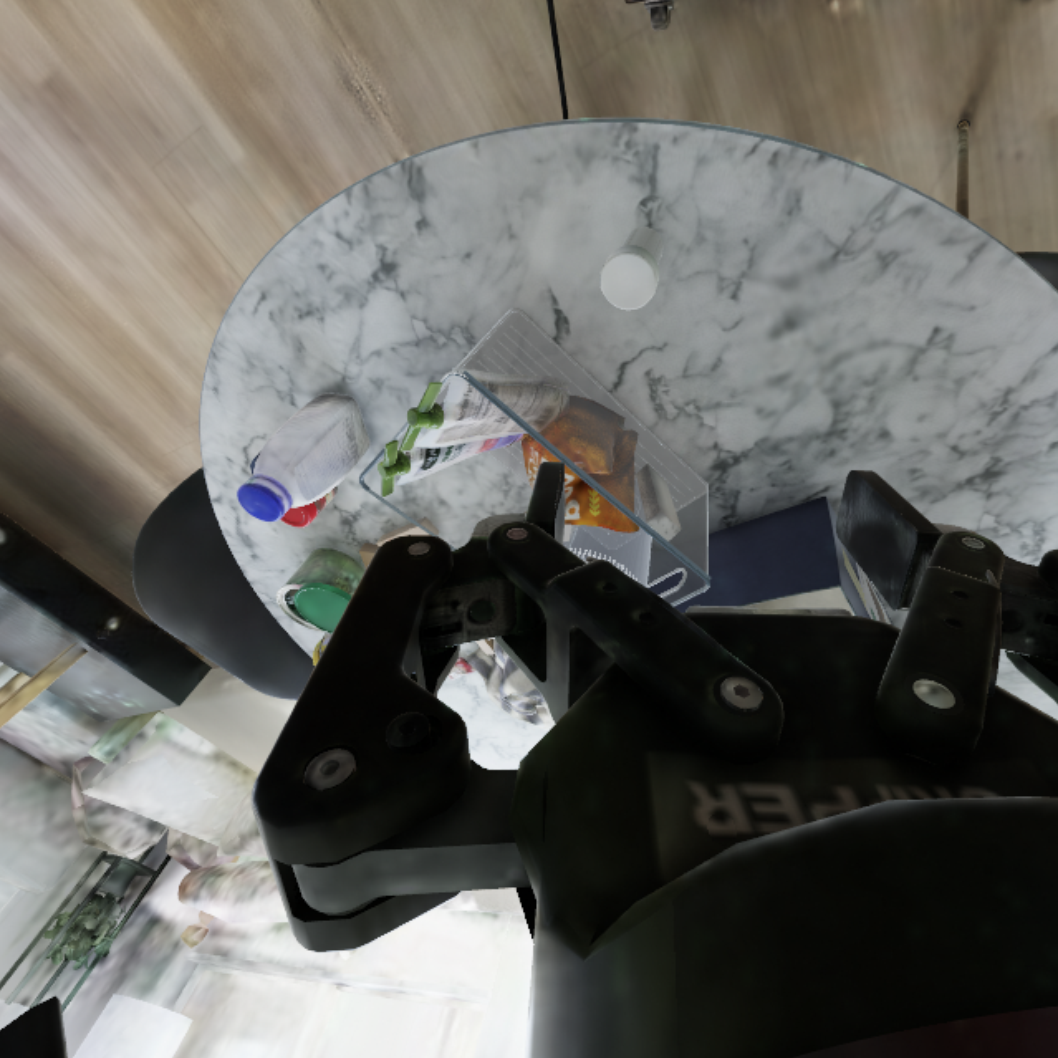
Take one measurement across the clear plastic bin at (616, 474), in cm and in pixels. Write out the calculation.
Physical span ≈ 24.3 cm
Edges: (472, 349), (708, 559)
Span in pixels = √((708 - 472)² + (559 - 349)²) = 316 px
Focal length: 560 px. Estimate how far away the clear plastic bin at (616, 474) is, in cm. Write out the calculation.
Depth = focal length × physical span / span in pixels = 560 × 24.3 / 316 = 43.1 cm
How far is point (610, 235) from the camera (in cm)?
41.6
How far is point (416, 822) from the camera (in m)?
0.067
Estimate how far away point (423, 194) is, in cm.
42.2
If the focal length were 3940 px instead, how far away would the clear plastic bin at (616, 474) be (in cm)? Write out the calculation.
Depth = focal length × physical span / span in pixels = 3940 × 24.3 / 316 = 303.0 cm
